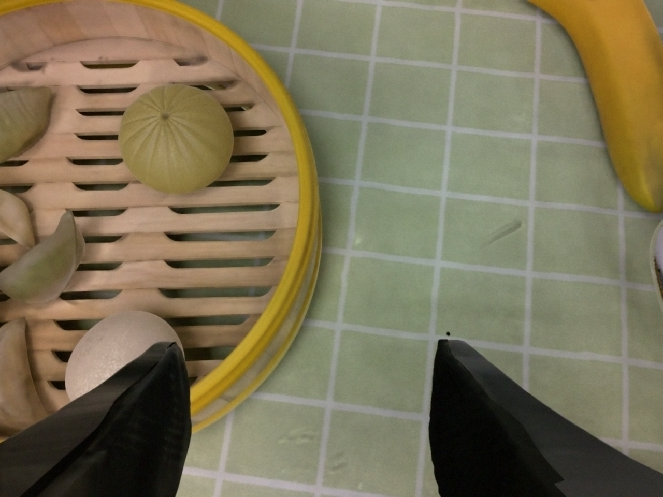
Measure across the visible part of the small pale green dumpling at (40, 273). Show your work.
Actual span ≈ 4.2 cm
Opposite edges: (13, 299), (82, 235)
Span in the image = sqrt((82 - 13)^2 + (299 - 235)^2) = 94 px
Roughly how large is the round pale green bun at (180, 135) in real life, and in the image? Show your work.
Actual span ≈ 5.2 cm
Opposite edges: (126, 166), (225, 111)
Span in the image = sqrt((225 - 126)^2 + (166 - 111)^2) = 113 px
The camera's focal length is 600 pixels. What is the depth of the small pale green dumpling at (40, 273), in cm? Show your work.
Distance = focal length * actual span / span in the image = 600 * 4.2 / 94 = 26.8 cm
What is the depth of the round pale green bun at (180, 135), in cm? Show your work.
Distance = focal length * actual span / span in the image = 600 * 5.2 / 113 = 27.6 cm
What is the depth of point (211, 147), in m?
0.273
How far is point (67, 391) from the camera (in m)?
0.244
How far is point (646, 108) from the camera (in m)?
0.300
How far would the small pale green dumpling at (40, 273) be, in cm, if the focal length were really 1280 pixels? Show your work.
Distance = focal length * actual span / span in the image = 1280 * 4.2 / 94 = 57.2 cm
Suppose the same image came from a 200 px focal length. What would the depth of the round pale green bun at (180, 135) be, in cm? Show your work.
Distance = focal length * actual span / span in the image = 200 * 5.2 / 113 = 9.2 cm
